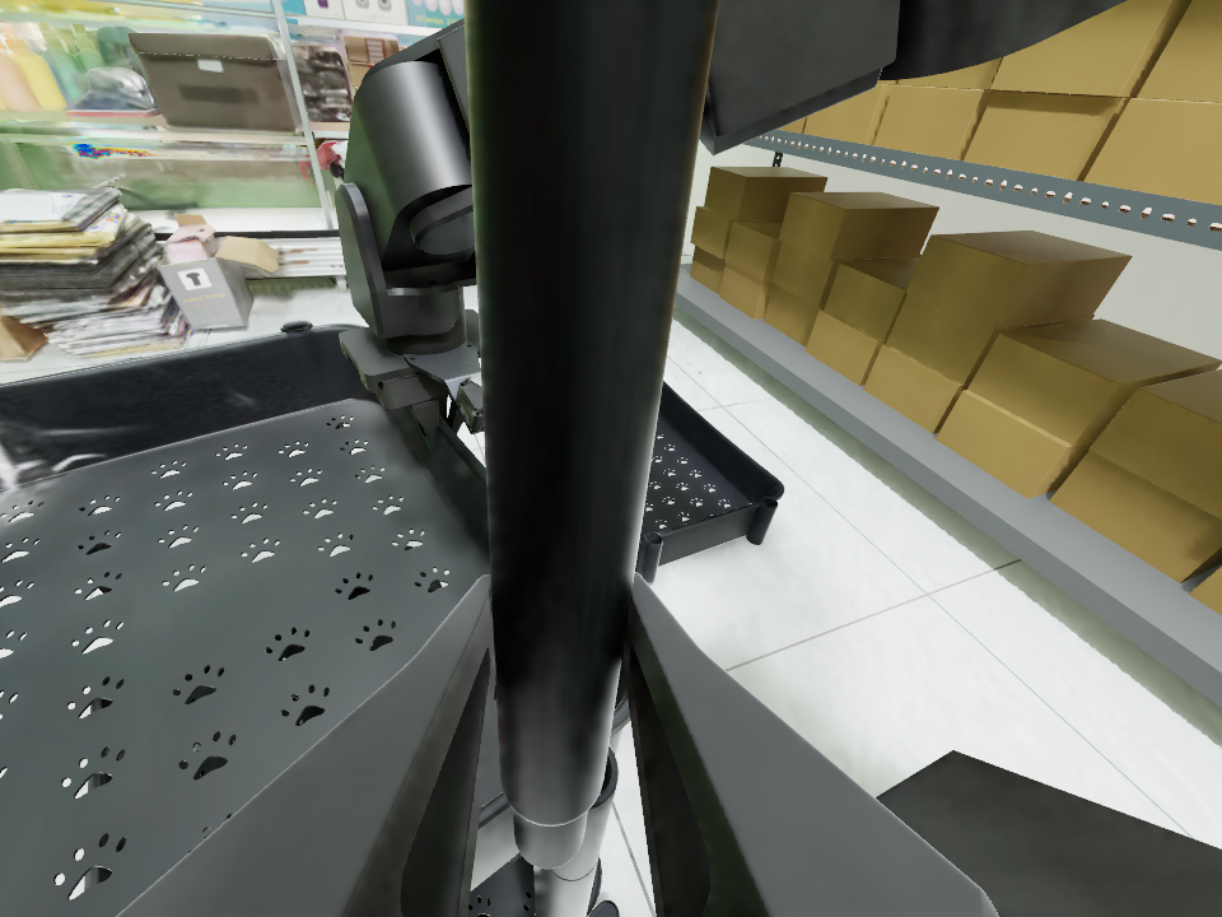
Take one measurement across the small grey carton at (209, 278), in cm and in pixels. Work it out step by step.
Real size ~ 29.2 cm
Opposite edges: (189, 326), (229, 235)
Apparent size = sqrt((229 - 189)**2 + (326 - 235)**2) = 99 px
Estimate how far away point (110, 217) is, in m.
1.203
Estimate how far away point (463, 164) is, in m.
0.237
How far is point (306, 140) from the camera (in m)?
1.465
